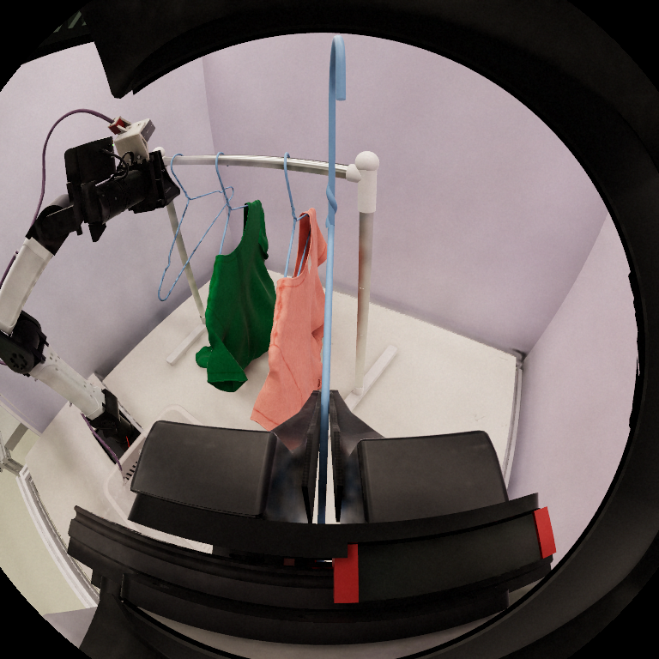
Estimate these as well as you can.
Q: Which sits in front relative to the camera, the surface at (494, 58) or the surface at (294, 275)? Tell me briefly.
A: The surface at (494, 58), by the look of it.
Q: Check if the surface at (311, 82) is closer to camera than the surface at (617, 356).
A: no
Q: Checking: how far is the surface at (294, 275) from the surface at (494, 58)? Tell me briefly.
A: Approximately 0.519 m.
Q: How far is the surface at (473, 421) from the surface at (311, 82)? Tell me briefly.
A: roughly 0.952 m
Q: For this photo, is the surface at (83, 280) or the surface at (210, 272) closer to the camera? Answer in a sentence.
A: That's the surface at (83, 280).
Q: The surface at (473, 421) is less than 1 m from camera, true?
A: yes
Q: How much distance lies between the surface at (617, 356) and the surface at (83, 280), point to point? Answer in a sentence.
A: The distance is about 1.240 m.
